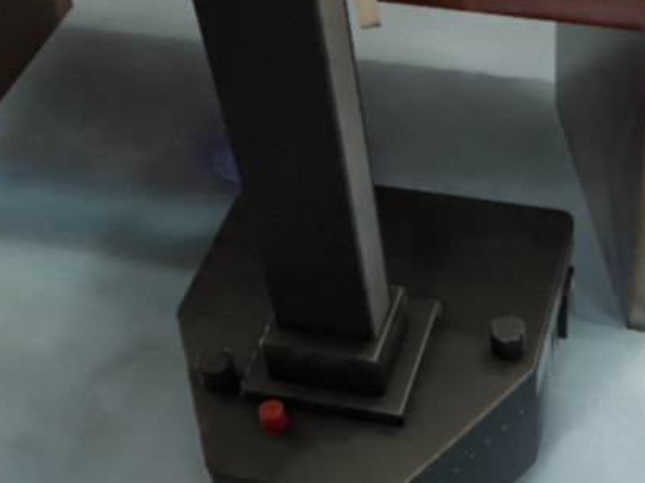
- is point (72,409) more distant from the lens than point (173,5)
Return a boolean.
- False
- is point (370,317) more distant from the lens than point (563,436)
Return a boolean.
- False
- Point (563,436) to point (390,467), how far?
- 0.45 m
- distance from camera to point (447,393)?
- 1.78 m
- Distance between point (173,5) and point (447,393) please
- 1.57 m
